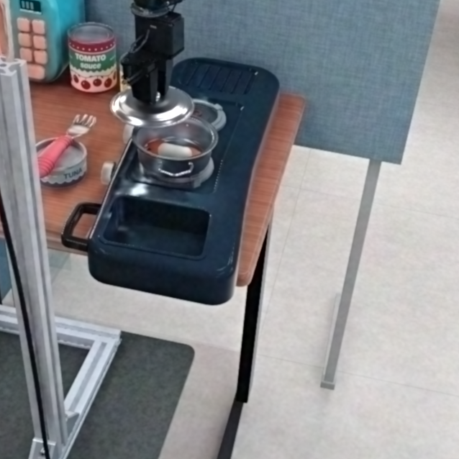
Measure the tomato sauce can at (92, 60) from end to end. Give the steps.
Actual size ≈ 10.4 cm
Opposite edges: (90, 22), (94, 94)
Size in the image = √((94 - 90)² + (94 - 22)²) = 72 px
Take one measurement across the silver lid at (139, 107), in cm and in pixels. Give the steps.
Actual size ≈ 9.4 cm
Opposite edges: (110, 108), (194, 106)
Size in the image = √((194 - 110)² + (108 - 106)²) = 84 px
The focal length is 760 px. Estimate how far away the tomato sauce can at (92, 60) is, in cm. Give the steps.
Distance from the camera = focal length × actual size / size in the image = 760 × 10.4 / 72 = 109.8 cm
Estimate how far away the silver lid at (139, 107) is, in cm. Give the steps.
Distance from the camera = focal length × actual size / size in the image = 760 × 9.4 / 84 = 85.0 cm
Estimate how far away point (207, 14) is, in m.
1.109
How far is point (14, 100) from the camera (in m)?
0.440
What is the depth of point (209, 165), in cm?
90.1
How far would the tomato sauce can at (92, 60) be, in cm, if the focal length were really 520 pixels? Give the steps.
Distance from the camera = focal length × actual size / size in the image = 520 × 10.4 / 72 = 75.1 cm
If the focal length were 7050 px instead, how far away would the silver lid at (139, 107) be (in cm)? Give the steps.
Distance from the camera = focal length × actual size / size in the image = 7050 × 9.4 / 84 = 788.9 cm
